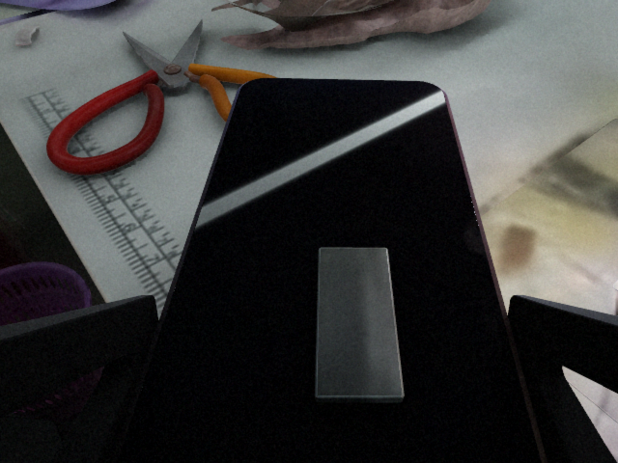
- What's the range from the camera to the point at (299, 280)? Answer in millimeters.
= 105
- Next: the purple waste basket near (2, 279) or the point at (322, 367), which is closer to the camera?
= point at (322, 367)
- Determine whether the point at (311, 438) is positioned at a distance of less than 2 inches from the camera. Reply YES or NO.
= NO
